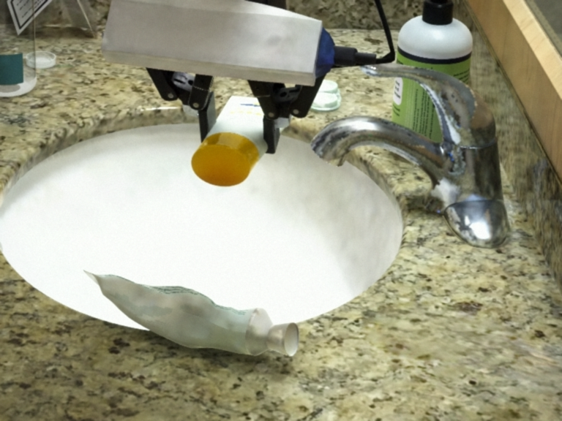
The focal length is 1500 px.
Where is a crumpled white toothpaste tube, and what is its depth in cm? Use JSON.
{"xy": [181, 317], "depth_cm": 107.6}
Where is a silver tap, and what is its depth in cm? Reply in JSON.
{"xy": [451, 96], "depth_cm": 125.2}
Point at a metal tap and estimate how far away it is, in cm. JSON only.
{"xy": [475, 221], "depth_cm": 124.7}
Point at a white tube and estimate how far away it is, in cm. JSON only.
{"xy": [225, 145], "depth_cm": 103.7}
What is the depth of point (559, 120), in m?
1.180
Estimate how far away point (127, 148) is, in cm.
148.6
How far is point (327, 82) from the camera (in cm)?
152.4
